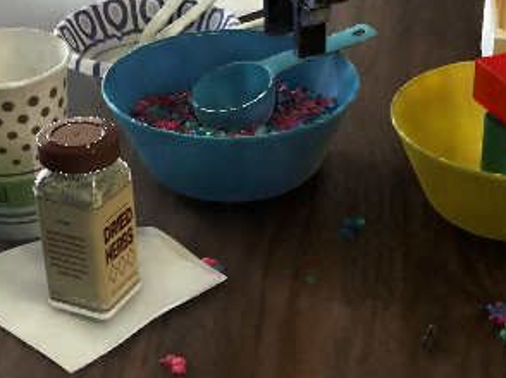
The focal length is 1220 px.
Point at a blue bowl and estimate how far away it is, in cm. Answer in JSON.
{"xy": [195, 174], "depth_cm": 79.2}
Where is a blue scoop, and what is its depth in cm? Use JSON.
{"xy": [250, 83], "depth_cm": 87.3}
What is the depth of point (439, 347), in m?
0.69
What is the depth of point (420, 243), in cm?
78.7
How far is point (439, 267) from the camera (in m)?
0.76
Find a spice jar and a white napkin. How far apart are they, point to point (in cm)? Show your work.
Spice jar: pixel (102, 282), depth ≈ 68.8 cm
White napkin: pixel (162, 274), depth ≈ 74.0 cm
Gap in the image plane ≈ 2.7 cm
Depth gap = 74.0 - 68.8 = 5.2 cm
Distance = √(gap in the image plane² + depth gap²) = √(2.7² + 5.2²) = 5.9 cm
